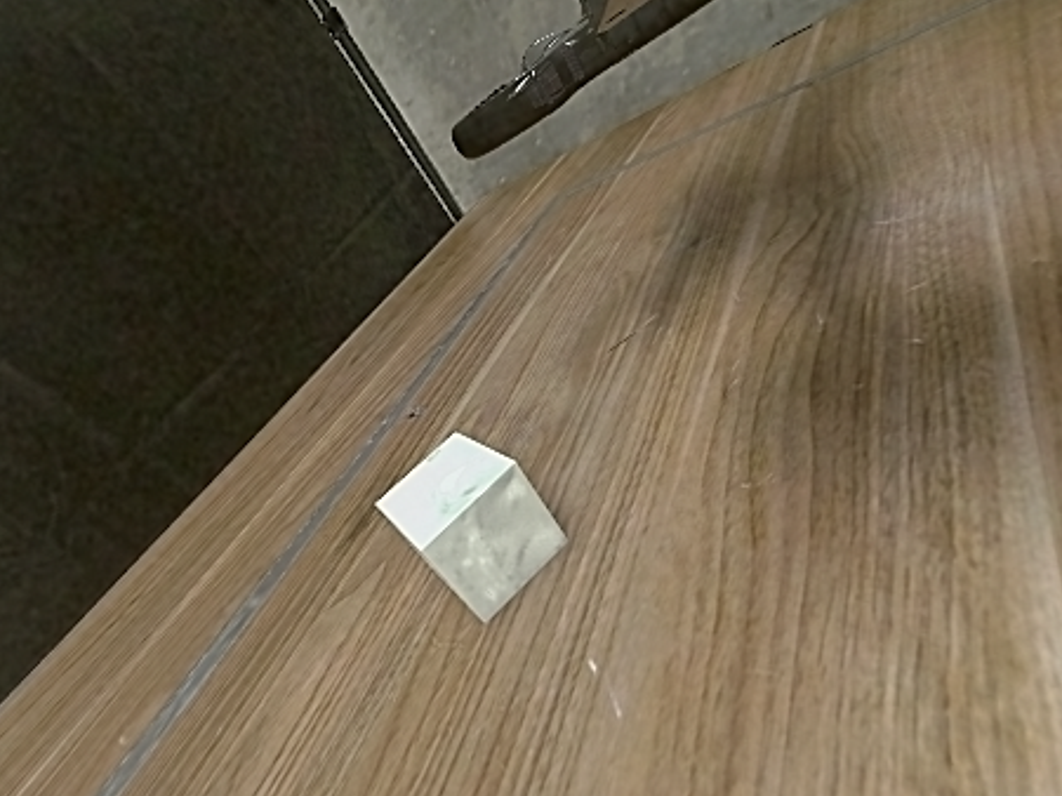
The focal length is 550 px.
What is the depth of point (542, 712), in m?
0.190
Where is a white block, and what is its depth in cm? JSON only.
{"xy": [469, 498], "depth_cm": 21.6}
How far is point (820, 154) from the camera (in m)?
0.385
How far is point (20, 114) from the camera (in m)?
0.513
